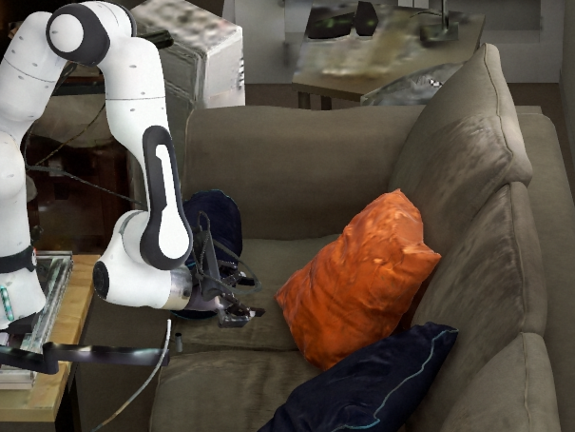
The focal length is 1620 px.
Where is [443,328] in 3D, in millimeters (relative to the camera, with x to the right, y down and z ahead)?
(303, 219, 3151)

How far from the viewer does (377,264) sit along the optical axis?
3.541 m

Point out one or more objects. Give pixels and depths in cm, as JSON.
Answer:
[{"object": "dark blue square pillow", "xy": [373, 415], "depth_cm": 292.6}, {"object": "orange pillow", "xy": [334, 321], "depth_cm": 357.0}]

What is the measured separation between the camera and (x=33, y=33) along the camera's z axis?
300.5 centimetres

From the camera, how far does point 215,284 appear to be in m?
3.003

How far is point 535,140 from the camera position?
3.984m

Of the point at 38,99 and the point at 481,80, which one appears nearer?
the point at 38,99

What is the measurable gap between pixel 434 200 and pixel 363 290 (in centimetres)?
29.3

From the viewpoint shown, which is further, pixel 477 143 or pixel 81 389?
pixel 477 143

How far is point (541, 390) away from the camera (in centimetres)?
279.3

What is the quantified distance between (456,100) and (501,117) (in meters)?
0.185

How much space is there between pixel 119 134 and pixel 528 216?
0.894 metres

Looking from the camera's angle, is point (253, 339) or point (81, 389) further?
point (253, 339)

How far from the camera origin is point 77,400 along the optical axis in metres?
3.348

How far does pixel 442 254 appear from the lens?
11.809ft

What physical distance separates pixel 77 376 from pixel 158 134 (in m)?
0.662

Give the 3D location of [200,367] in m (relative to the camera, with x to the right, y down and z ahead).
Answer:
(-0.197, 0.342, 3.655)

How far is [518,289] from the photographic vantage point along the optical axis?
306.0cm
